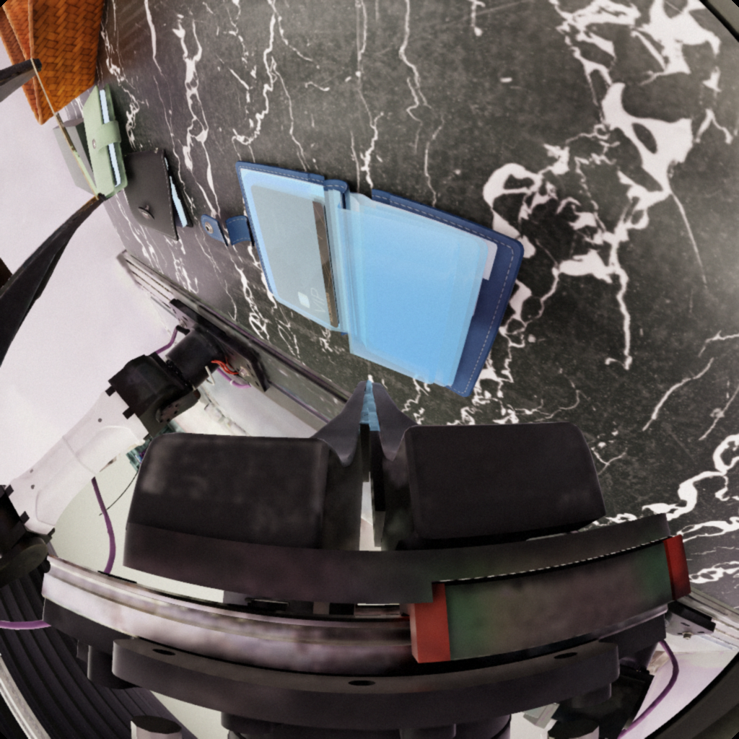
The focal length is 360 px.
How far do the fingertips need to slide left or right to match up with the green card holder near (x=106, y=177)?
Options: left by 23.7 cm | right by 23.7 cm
left by 23.7 cm
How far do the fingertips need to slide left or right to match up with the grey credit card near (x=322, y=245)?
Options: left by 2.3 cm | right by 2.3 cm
left by 2.3 cm
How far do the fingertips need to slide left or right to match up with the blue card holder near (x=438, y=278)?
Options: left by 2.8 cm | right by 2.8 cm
right by 2.8 cm
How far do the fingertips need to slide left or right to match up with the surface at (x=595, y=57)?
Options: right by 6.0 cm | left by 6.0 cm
right by 6.0 cm
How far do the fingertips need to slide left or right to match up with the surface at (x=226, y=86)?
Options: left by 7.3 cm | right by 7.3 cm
left by 7.3 cm
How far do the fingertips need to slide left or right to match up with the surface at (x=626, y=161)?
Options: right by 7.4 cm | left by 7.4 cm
right by 7.4 cm
